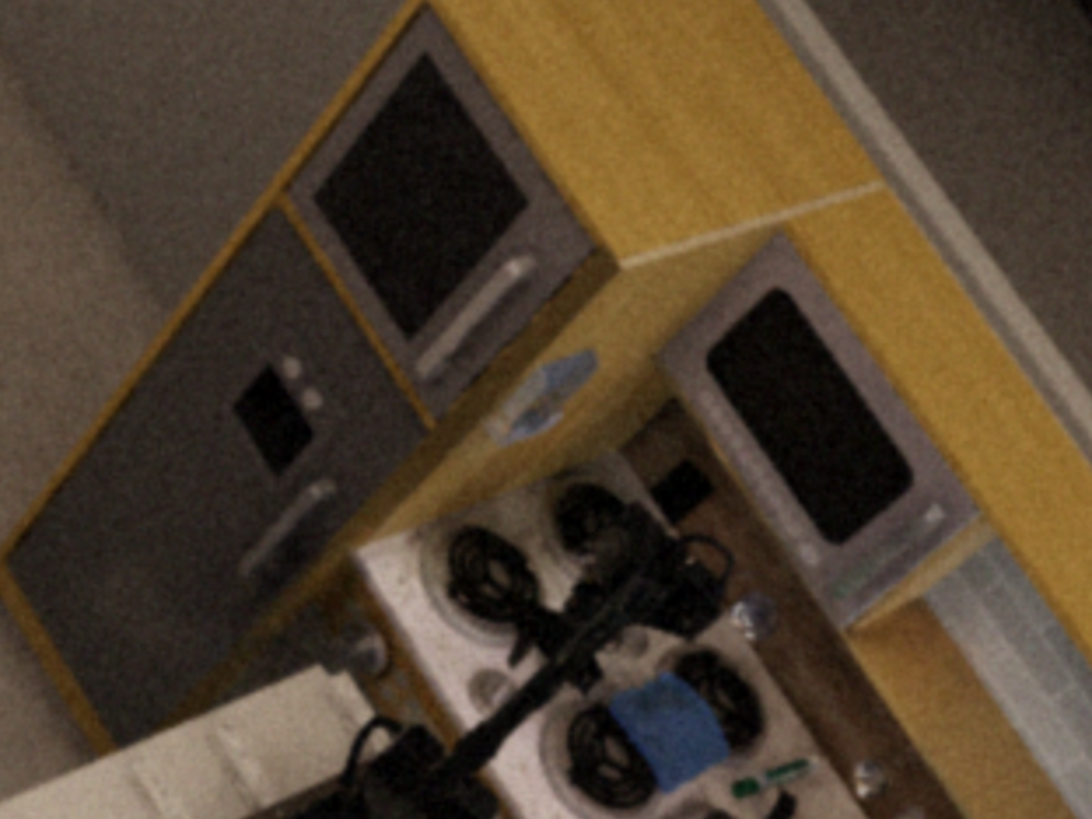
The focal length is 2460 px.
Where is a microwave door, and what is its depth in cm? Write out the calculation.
Position in the image: (873, 470)
Edges: (717, 294), (912, 569)
Size in the image = sqrt((912 - 717)^2 + (569 - 294)^2) = 337 px
Physical size: about 30.2 cm
Depth = focal length * physical size / size in the image = 2460 * 30.2 / 337 = 220.5 cm
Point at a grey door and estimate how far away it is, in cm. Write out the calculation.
Position in the image: (481, 257)
Edges: (357, 101), (517, 335)
Size in the image = sqrt((517 - 357)^2 + (335 - 101)^2) = 283 px
Physical size: about 25.2 cm
Depth = focal length * physical size / size in the image = 2460 * 25.2 / 283 = 219.1 cm
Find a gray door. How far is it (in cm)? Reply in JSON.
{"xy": [120, 540], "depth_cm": 250.8}
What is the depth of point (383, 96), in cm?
209.2
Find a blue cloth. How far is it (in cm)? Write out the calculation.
Position in the image: (663, 712)
Edges: (644, 682), (701, 773)
Size in the image = sqrt((701 - 644)^2 + (773 - 682)^2) = 107 px
Physical size: about 10.2 cm
Depth = focal length * physical size / size in the image = 2460 * 10.2 / 107 = 234.5 cm
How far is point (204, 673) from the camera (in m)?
2.47
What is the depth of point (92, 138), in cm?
310.9
